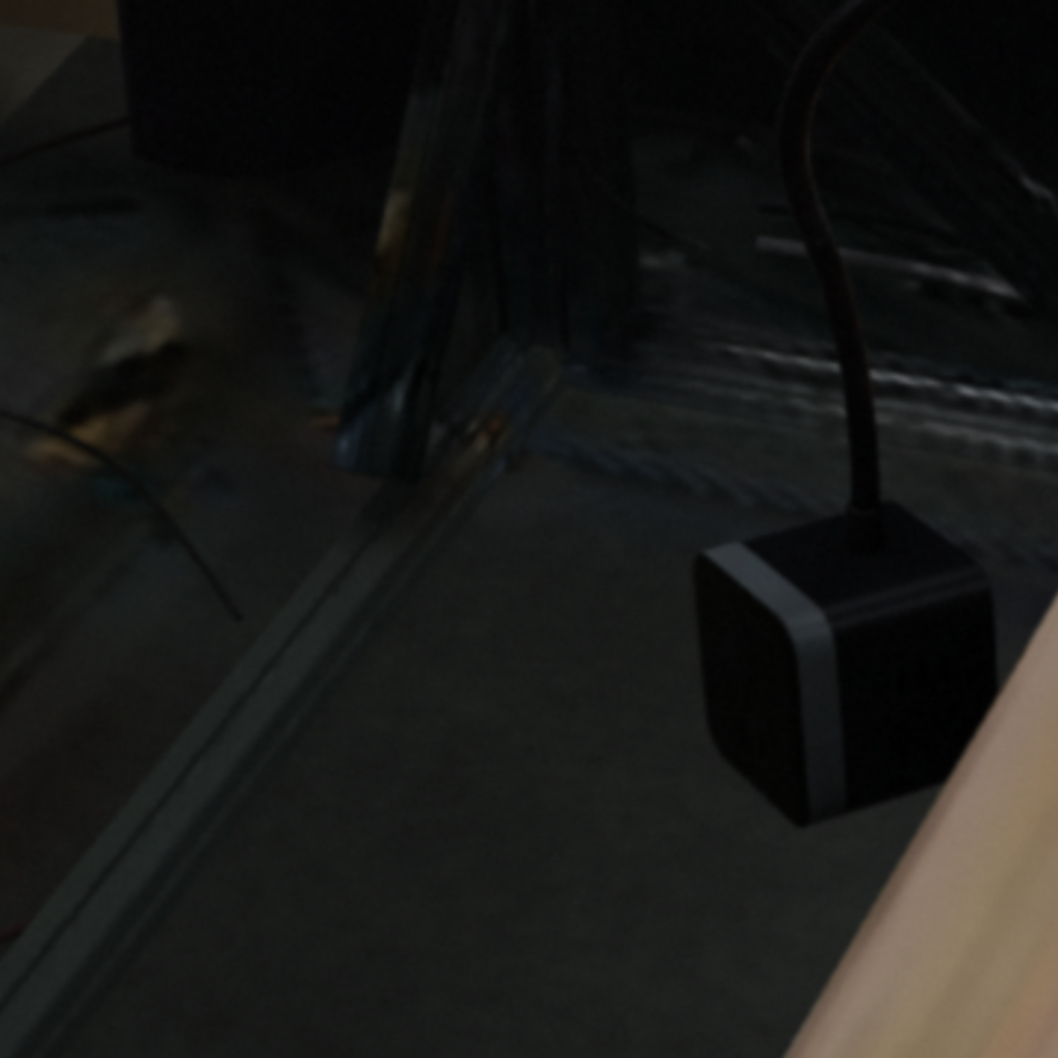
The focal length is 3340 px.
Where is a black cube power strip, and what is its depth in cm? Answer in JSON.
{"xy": [852, 616], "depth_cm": 81.7}
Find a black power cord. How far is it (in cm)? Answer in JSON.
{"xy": [808, 202], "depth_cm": 77.8}
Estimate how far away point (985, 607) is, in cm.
83.1
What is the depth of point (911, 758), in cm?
83.8
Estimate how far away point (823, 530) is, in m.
0.856
